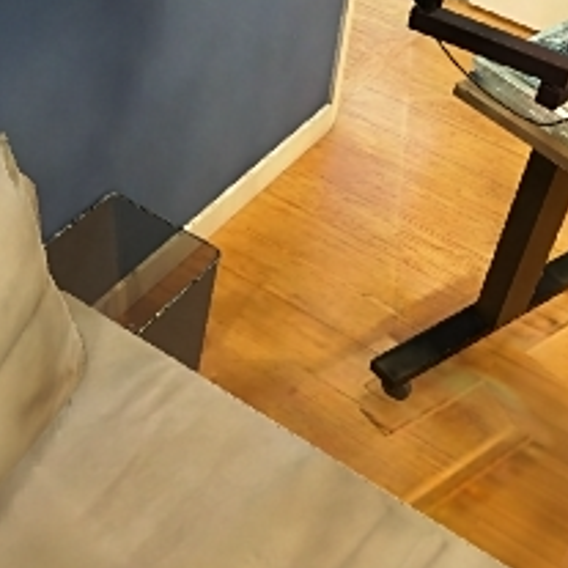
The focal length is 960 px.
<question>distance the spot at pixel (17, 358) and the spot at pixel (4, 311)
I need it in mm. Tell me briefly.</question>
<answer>About 66 mm apart.</answer>
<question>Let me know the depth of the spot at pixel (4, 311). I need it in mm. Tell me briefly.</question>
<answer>That's 1103 mm.</answer>
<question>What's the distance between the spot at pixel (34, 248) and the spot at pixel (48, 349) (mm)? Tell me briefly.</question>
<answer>Roughly 131 mm in a straight line.</answer>
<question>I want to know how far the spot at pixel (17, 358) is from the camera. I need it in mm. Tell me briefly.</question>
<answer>It's 1136 mm away.</answer>
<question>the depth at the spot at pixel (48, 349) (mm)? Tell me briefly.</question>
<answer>Depth: 1189 mm.</answer>
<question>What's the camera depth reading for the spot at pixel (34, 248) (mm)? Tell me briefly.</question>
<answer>Somewhere near 1155 mm.</answer>
